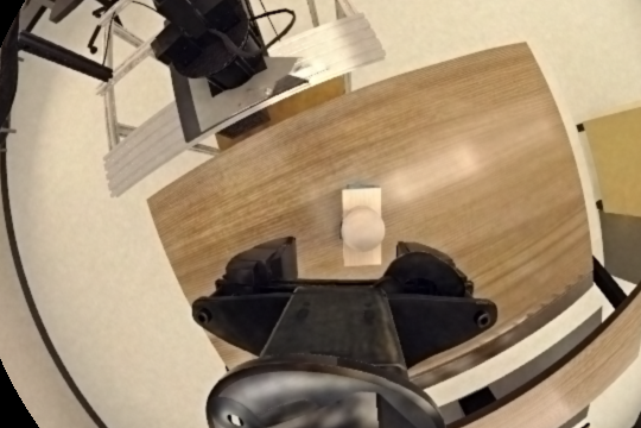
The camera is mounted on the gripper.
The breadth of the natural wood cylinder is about 2.8 cm.
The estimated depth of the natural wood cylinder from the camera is 17.2 cm.
